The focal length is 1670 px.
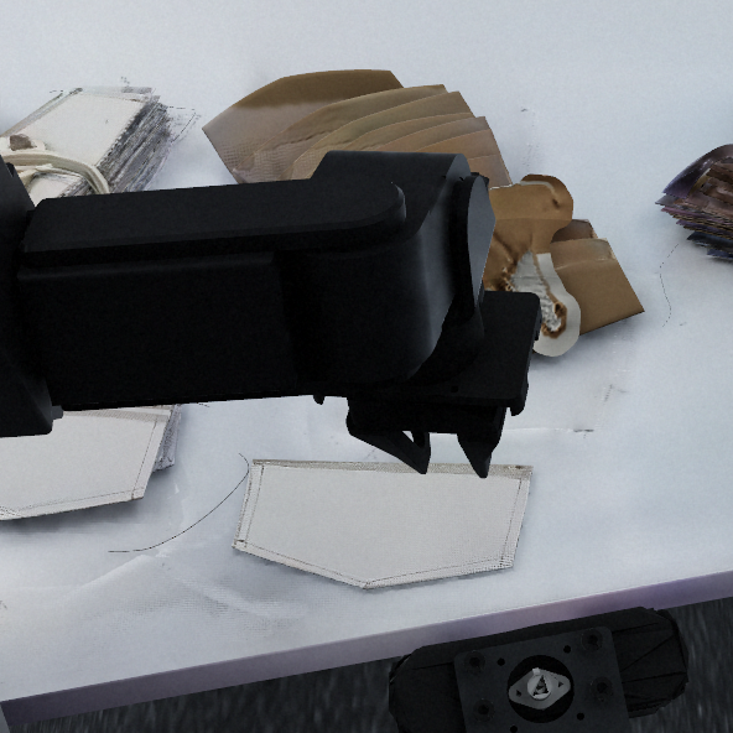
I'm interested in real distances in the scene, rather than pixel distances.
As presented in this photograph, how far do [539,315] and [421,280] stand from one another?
138 mm

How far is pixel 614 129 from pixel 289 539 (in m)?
0.404

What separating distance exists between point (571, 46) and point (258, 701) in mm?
971

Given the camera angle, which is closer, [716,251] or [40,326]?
[40,326]

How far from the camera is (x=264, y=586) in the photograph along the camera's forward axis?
936 millimetres

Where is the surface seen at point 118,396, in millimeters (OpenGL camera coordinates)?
(-100, -12, -684)

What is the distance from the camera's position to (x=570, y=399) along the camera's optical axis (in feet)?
3.269

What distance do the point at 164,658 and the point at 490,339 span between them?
0.274 m

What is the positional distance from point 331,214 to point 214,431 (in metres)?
0.397

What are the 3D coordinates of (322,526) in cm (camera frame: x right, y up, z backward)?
(-2.5, -9.2, -95.5)

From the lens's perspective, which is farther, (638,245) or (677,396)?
(638,245)

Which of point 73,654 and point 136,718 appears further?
point 136,718

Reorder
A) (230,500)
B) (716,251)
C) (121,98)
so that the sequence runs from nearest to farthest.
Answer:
(230,500), (716,251), (121,98)

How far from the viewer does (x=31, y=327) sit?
66.9cm

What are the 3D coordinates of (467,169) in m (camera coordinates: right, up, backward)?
(0.044, 0.086, -0.731)

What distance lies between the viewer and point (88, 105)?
1203 mm

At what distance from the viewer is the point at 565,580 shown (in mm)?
903

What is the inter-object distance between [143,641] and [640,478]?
293 mm

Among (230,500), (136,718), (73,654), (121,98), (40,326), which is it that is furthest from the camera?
(136,718)

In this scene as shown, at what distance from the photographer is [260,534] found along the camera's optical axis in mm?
959

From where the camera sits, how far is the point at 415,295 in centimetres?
66.6

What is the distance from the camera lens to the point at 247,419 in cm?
103.0

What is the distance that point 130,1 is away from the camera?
1.384 meters
